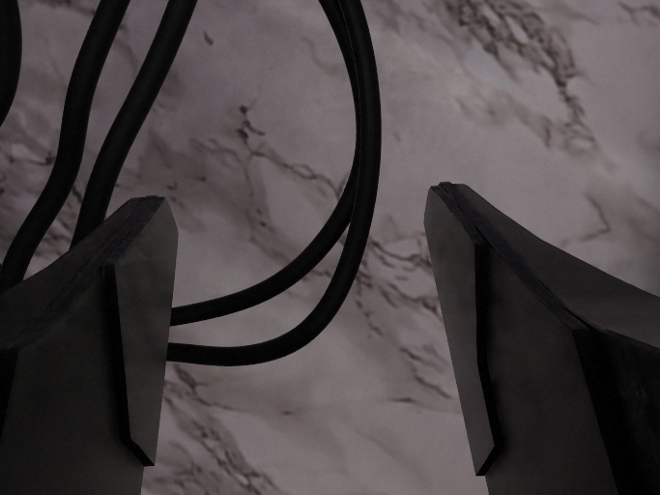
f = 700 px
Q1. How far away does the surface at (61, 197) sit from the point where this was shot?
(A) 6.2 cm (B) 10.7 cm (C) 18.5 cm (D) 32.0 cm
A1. (C) 18.5 cm

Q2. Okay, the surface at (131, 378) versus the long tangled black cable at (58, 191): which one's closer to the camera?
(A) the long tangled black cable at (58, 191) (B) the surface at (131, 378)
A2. (B) the surface at (131, 378)

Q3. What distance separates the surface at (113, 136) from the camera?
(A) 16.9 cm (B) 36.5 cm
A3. (A) 16.9 cm

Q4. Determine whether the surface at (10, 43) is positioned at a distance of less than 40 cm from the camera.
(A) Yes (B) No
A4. (A) Yes

